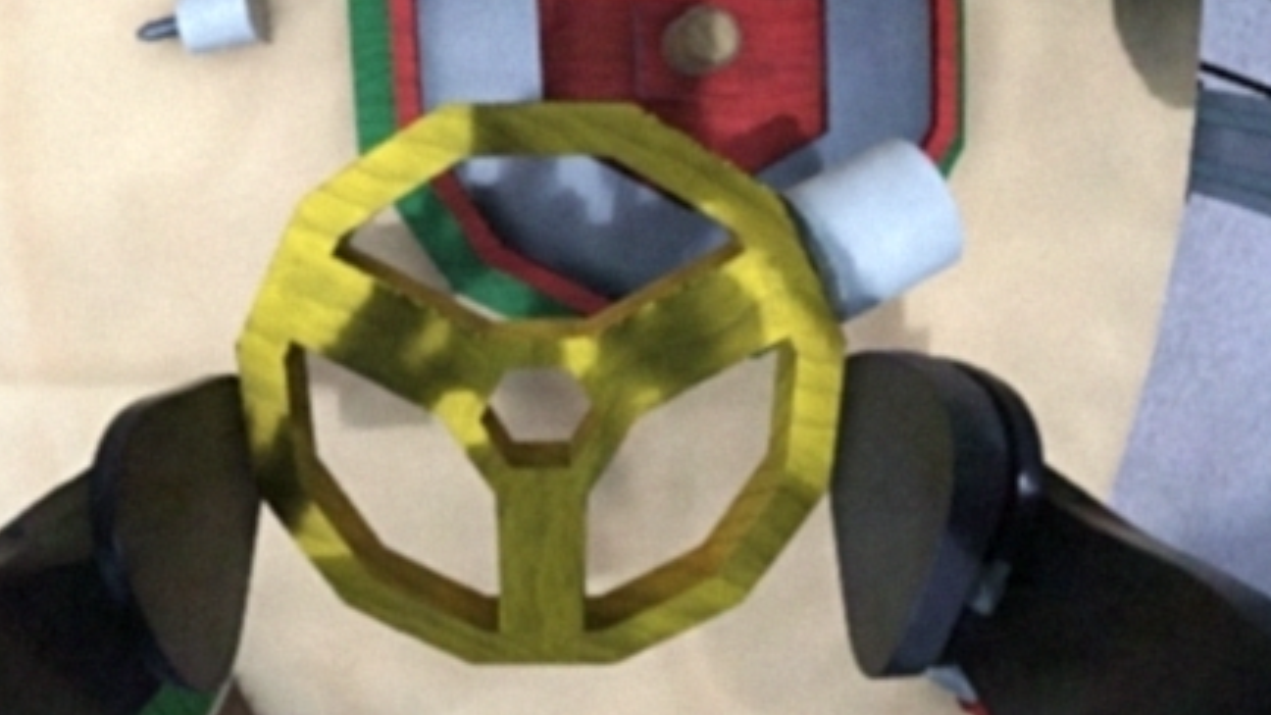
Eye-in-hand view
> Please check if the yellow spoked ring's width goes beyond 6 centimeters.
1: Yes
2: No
1
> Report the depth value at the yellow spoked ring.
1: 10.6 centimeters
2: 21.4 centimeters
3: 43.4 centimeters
1
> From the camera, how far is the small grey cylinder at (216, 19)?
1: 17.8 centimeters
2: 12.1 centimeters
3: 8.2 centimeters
1
